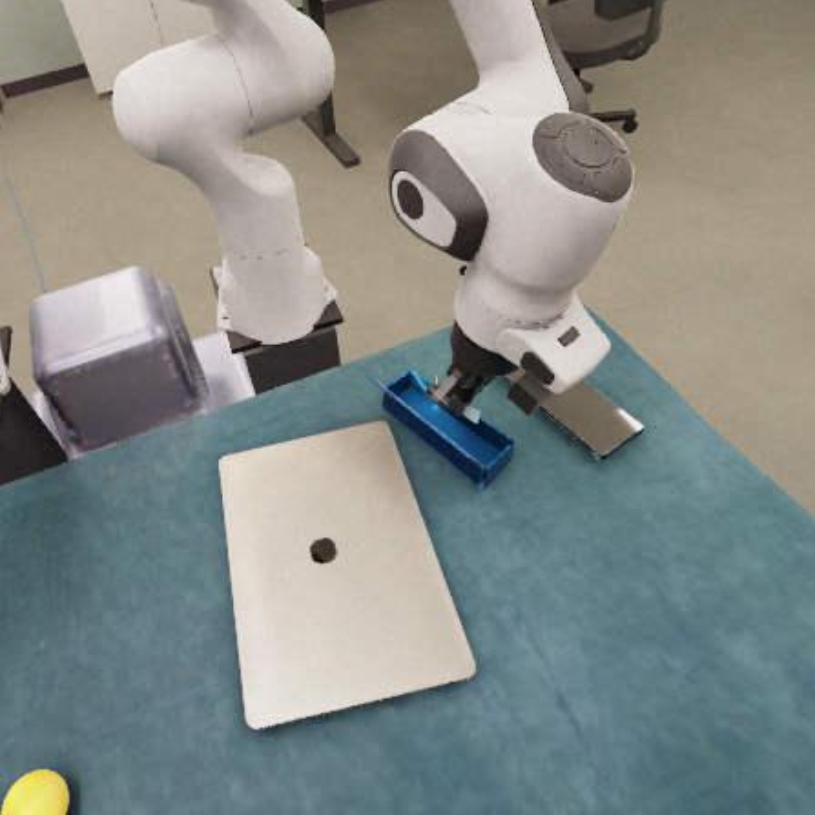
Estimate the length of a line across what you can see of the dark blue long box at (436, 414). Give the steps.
True span: about 17.0 cm
Endpoints: (395, 381), (503, 469)
Span in the image = sqrt((503 - 395)^2 + (469 - 381)^2) = 139 px
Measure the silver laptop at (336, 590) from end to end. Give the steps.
True span: about 29.6 cm
Endpoints: (301, 437), (363, 703)
Span in the image = sqrt((363 - 301)^2 + (703 - 437)^2) = 273 px
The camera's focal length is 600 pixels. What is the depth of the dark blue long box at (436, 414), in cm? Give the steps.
Distance = focal length * true span / span in the image = 600 * 17.0 / 139 = 73.4 cm
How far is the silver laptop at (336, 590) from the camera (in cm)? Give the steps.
Distance = focal length * true span / span in the image = 600 * 29.6 / 273 = 65.1 cm
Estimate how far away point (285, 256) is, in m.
0.789
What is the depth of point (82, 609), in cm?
63.3
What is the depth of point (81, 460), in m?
0.770
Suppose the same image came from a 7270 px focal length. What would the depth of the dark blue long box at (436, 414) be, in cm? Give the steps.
Distance = focal length * true span / span in the image = 7270 * 17.0 / 139 = 889.1 cm
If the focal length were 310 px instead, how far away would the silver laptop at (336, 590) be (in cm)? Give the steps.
Distance = focal length * true span / span in the image = 310 * 29.6 / 273 = 33.6 cm
